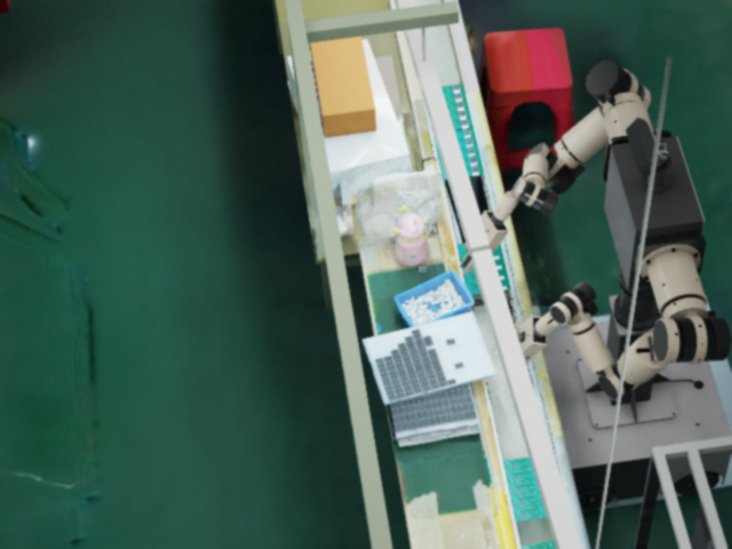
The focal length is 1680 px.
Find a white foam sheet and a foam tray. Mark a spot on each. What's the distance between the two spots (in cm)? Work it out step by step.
White foam sheet: at (468, 341), depth ≈ 459.6 cm
Foam tray: at (410, 414), depth ≈ 448.4 cm
Difference across the image ≈ 25.1 cm
Depth difference = 459.6 − 448.4 = 11.2 cm
Total distance = √(difference across the image² + depth difference²) = √(25.1² + 11.2²) = 27.5 cm
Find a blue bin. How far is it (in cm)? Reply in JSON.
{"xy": [440, 278], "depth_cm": 475.2}
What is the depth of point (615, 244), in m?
4.495
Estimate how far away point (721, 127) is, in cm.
607.1
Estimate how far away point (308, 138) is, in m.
3.914
